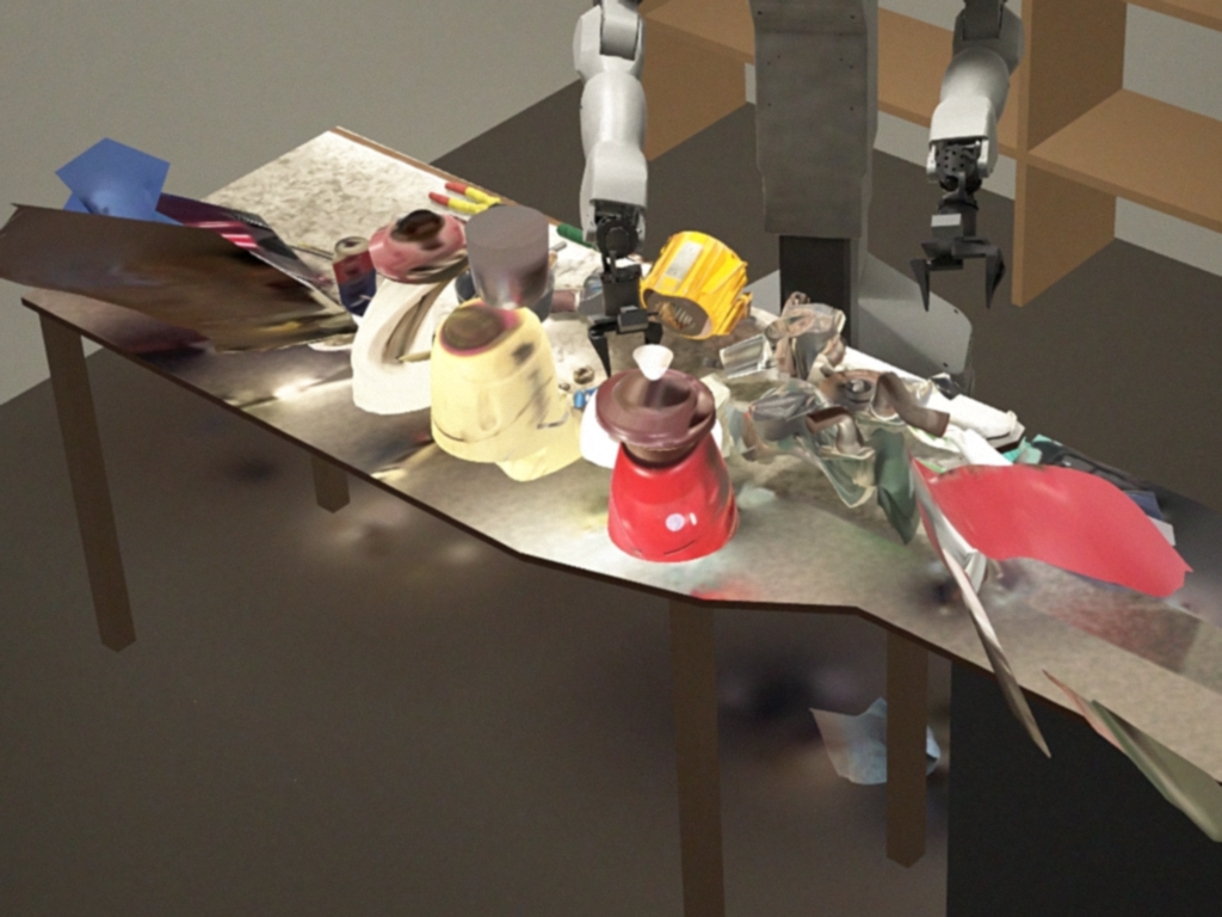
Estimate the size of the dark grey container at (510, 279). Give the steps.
Real size: about 15.5 cm
Edge pixels: (505, 205), (509, 310)
Size in pixels = sqrt((509 - 505)^2 + (310 - 205)^2) = 105 px
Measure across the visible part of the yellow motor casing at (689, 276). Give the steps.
Real size: about 17.5 cm
Edge pixels: (667, 241), (726, 334)
Size in pixels = sqrt((726 - 667)^2 + (334 - 241)^2) = 110 px
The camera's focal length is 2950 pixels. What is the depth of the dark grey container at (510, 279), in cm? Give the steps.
Distance from the camera = focal length * real size / size in pixels = 2950 * 15.5 / 105 = 435.5 cm
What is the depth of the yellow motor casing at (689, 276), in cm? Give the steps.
Distance from the camera = focal length * real size / size in pixels = 2950 * 17.5 / 110 = 469.3 cm
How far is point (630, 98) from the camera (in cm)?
467.5
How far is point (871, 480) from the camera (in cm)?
417.3
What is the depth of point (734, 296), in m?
4.680
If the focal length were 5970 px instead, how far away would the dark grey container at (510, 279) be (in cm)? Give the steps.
Distance from the camera = focal length * real size / size in pixels = 5970 * 15.5 / 105 = 881.3 cm
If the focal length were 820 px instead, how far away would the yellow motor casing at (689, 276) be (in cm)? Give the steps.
Distance from the camera = focal length * real size / size in pixels = 820 * 17.5 / 110 = 130.5 cm
